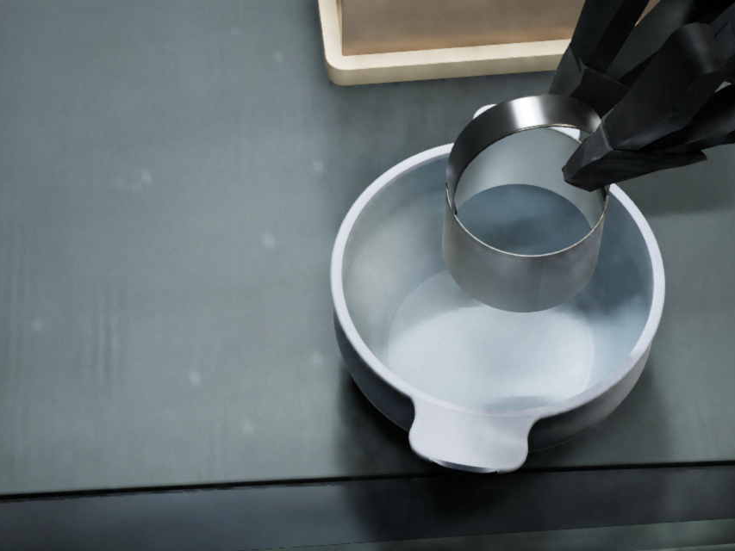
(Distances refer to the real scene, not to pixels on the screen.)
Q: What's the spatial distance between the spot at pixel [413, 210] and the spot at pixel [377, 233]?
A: About 0.018 metres.
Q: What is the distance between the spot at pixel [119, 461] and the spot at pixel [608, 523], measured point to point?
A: About 0.177 metres.
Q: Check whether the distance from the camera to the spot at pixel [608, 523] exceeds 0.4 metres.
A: Yes.
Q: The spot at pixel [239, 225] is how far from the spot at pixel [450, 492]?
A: About 0.141 metres.
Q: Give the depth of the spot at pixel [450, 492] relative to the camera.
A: About 0.707 metres.
